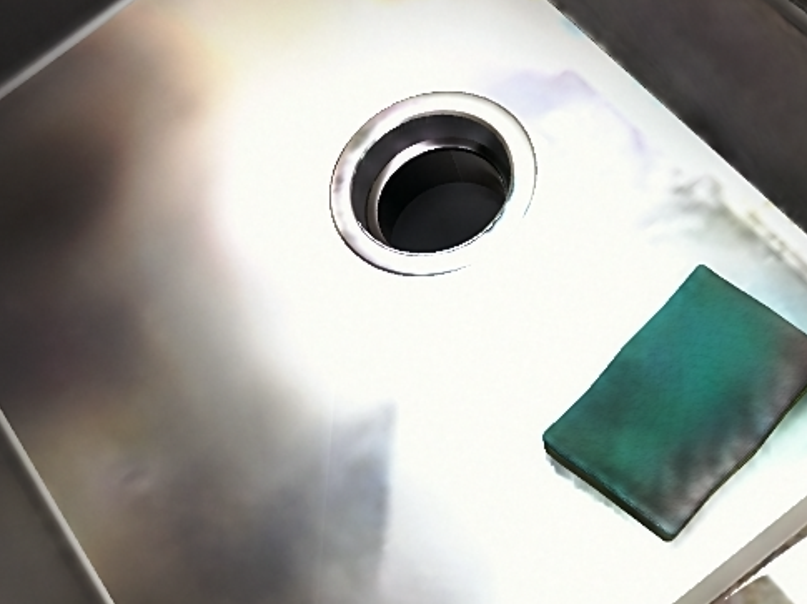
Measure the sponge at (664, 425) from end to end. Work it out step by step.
Physical size ≈ 11.4 cm
Opposite edges: (602, 494), (772, 309)
Size in the image = √((772 - 602)² + (494 - 309)²) = 251 px
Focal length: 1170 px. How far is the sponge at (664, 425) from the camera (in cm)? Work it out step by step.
Depth = focal length · physical size / size in the image = 1170 · 11.4 / 251 = 53.1 cm
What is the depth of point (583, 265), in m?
0.58
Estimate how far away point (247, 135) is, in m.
0.65
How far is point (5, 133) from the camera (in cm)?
69.3
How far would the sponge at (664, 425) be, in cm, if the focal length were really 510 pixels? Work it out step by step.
Depth = focal length · physical size / size in the image = 510 · 11.4 / 251 = 23.2 cm
